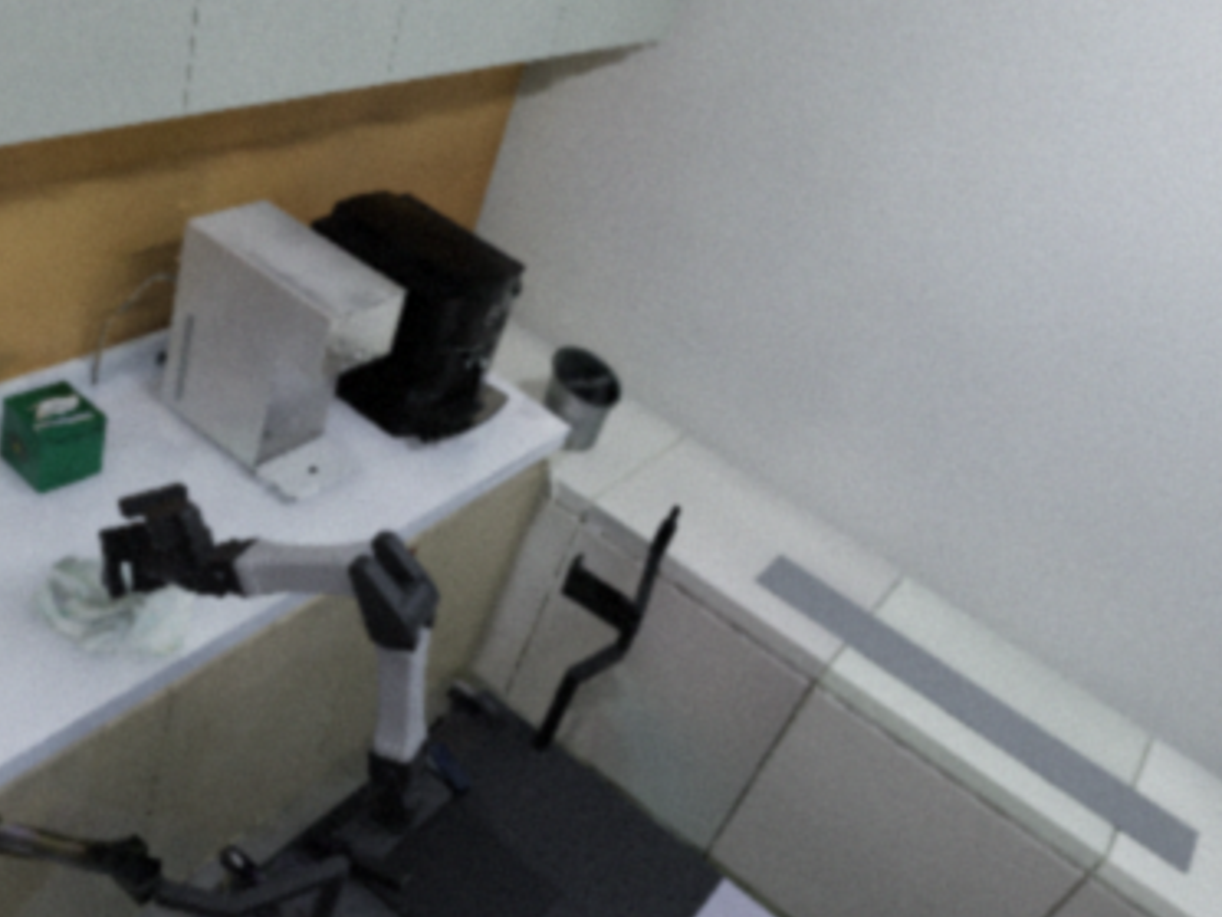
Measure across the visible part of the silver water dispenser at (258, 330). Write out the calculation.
Real size ≈ 41.0 cm
Edges: (195, 427), (321, 237)
Size in the image = √((321 - 195)² + (427 - 237)²) = 228 px
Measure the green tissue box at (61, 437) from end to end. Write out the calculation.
Real size ≈ 15.9 cm
Edges: (0, 437), (105, 437)
Size in the image = 105 - 0 = 105 px
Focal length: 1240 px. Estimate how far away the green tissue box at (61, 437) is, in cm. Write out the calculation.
Depth = focal length · real size / size in the image = 1240 · 15.9 / 105 = 187.8 cm
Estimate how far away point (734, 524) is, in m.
2.731
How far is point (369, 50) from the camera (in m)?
1.853
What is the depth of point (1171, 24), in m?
2.120
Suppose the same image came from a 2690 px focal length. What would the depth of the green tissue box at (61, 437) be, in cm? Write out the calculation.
Depth = focal length · real size / size in the image = 2690 · 15.9 / 105 = 407.3 cm
